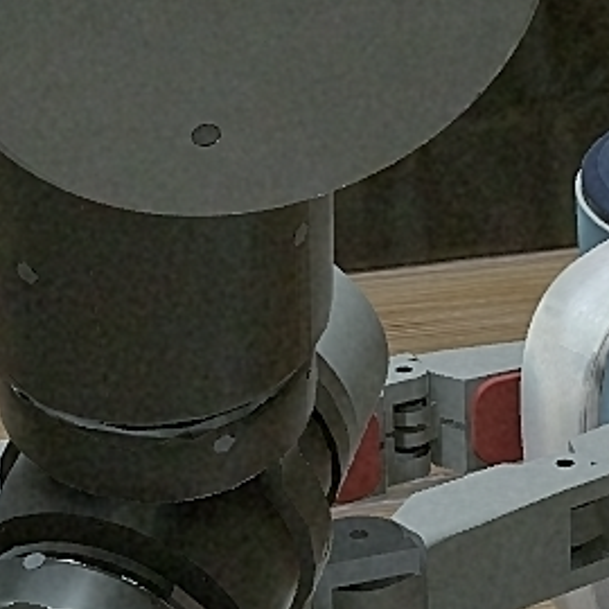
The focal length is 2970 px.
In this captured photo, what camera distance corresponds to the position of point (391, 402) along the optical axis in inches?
38.40

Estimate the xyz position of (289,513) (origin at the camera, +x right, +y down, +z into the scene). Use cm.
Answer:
(-0.3, 4.9, 69.0)

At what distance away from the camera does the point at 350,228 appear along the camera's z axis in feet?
5.34

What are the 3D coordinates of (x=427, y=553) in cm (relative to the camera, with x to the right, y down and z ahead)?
(3.6, 7.3, 86.8)

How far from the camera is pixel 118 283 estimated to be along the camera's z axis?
0.61 metres

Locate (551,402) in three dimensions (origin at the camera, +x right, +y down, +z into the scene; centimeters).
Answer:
(8.0, 3.2, 96.3)

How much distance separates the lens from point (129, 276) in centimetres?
60.6

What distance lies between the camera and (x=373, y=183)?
1620 mm

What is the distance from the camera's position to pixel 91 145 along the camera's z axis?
449 millimetres

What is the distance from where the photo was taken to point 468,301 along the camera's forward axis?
62.61 inches

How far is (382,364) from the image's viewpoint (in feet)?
2.44

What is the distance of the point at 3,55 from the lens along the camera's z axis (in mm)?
434
